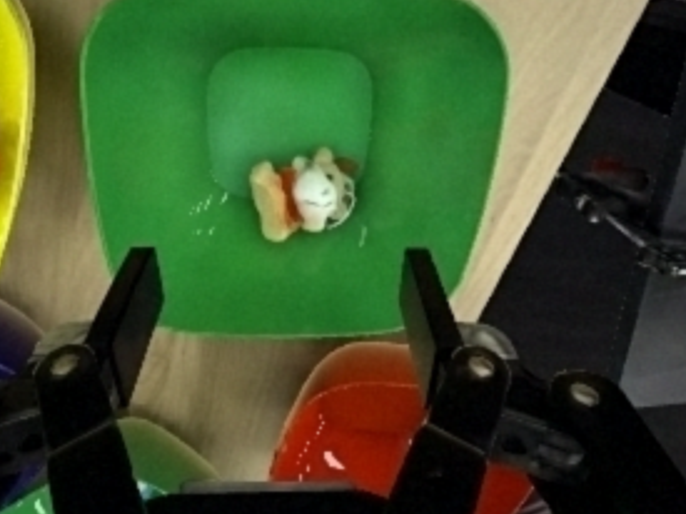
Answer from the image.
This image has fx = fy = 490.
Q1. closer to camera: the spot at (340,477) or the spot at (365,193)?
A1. Closer: the spot at (365,193)

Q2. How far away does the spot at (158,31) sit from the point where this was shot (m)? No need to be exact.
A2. That's 0.22 meters.

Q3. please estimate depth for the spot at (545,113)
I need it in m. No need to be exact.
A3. Its depth is about 0.32 meters.

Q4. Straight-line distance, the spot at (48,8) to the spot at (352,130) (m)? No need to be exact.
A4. I get 0.19 meters.

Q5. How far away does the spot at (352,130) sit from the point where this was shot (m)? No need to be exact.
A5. Maybe 0.30 meters.

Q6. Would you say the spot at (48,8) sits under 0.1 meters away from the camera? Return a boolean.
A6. False

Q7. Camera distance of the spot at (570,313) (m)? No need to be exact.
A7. Close to 1.75 meters.

